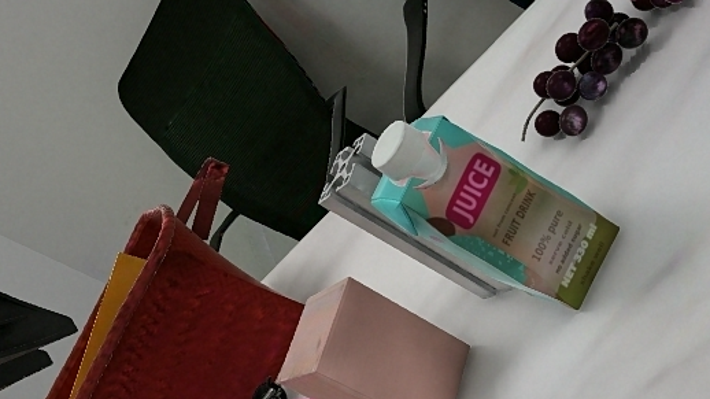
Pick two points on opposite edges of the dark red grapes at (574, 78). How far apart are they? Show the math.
Real span ≈ 9.3 cm
Endpoints: (538, 132), (620, 12)
Span in the image = √((620 - 538)² + (132 - 12)²) = 145 px
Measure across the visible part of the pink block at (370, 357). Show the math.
Real span ≈ 11.3 cm
Endpoints: (299, 323), (456, 398)
Span in the image = √((456 - 299)² + (398 - 323)²) = 174 px
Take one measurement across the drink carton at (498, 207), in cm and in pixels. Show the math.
Real span ≈ 6.6 cm
Endpoints: (468, 264), (522, 164)
Span in the image = √((522 - 468)² + (264 - 164)²) = 114 px
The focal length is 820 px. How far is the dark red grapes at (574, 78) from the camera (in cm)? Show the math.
Distance from the camera = focal length × real span / span in the image = 820 × 9.3 / 145 = 52.6 cm
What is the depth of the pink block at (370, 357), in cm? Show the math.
Distance from the camera = focal length × real span / span in the image = 820 × 11.3 / 174 = 53.3 cm
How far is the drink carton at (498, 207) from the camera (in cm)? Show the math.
Distance from the camera = focal length × real span / span in the image = 820 × 6.6 / 114 = 47.5 cm
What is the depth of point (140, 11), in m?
1.62
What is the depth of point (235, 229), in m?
2.09
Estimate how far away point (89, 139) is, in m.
1.90
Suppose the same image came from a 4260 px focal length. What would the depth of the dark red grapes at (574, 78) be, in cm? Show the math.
Distance from the camera = focal length × real span / span in the image = 4260 × 9.3 / 145 = 273.2 cm
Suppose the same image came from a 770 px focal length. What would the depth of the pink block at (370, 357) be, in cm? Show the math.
Distance from the camera = focal length × real span / span in the image = 770 × 11.3 / 174 = 50.0 cm
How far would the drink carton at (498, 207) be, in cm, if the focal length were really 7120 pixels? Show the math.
Distance from the camera = focal length × real span / span in the image = 7120 × 6.6 / 114 = 412.2 cm
